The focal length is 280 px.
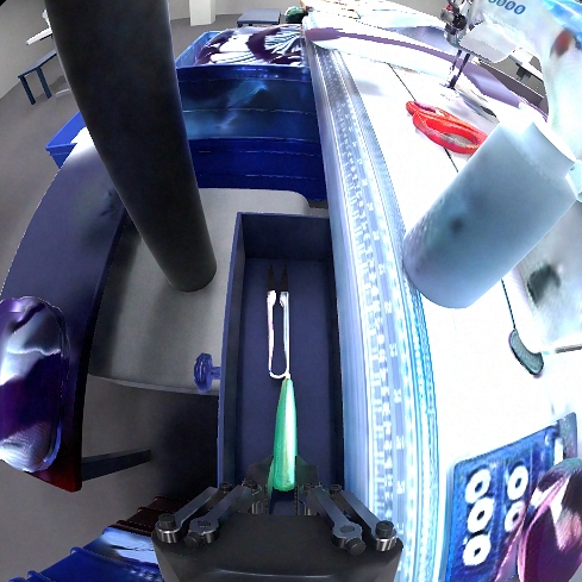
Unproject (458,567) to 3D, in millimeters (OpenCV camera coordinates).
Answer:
(93, 154, 83)

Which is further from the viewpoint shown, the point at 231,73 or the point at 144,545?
the point at 231,73

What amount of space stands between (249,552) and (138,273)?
0.70 m

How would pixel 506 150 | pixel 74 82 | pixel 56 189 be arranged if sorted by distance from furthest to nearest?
1. pixel 56 189
2. pixel 74 82
3. pixel 506 150

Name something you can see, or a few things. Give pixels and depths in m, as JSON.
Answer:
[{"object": "pale thread cone", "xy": [487, 220], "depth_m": 0.098}]

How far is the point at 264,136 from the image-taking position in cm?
83.4

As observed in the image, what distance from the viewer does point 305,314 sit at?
0.27 meters

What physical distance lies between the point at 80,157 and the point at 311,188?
33.04 inches

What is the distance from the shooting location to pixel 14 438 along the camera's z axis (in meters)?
0.27

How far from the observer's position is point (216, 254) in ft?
2.25

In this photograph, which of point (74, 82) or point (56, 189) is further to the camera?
point (56, 189)

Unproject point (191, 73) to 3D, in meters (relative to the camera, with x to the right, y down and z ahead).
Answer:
(-0.284, -0.614, 0.603)

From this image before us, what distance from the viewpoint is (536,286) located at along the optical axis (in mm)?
159

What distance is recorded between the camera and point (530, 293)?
164 mm

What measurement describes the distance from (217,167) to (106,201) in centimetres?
49.0

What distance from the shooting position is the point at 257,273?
0.934ft

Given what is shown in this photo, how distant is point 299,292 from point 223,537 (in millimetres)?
226

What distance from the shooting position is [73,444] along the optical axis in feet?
1.12
